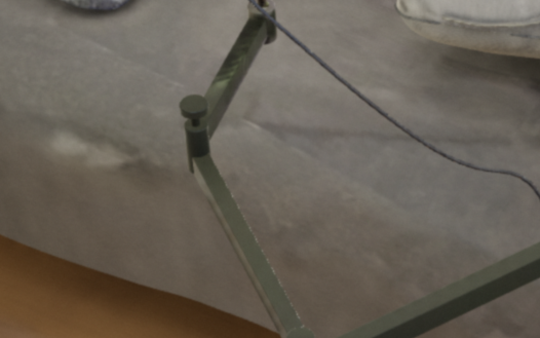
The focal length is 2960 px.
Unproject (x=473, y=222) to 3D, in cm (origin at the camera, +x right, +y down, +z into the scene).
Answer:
(26.0, 6.8, 378.5)

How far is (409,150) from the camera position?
151.72 inches

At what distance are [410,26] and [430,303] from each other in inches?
44.71

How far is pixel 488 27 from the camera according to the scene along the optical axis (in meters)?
3.693

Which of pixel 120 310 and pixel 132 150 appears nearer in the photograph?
pixel 132 150

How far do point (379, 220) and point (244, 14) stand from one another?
1.270 feet

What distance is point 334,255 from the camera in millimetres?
3883

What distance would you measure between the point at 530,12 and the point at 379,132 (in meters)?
0.309

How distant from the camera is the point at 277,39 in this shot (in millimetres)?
3994

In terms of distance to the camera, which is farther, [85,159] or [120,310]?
[120,310]

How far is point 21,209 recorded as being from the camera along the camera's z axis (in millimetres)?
4174

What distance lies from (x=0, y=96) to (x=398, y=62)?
0.566 metres

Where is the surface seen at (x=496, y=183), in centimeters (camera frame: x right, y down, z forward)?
(29.0, 1.8, 380.5)

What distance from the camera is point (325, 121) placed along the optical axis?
12.786 feet

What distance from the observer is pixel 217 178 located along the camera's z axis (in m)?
2.790

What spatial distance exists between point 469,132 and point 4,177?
70.5cm

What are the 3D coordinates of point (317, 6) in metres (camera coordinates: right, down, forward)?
(0.065, -0.221, 4.038)

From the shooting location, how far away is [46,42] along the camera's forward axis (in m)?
4.079

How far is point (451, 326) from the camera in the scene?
150.30 inches

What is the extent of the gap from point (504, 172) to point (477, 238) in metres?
0.784
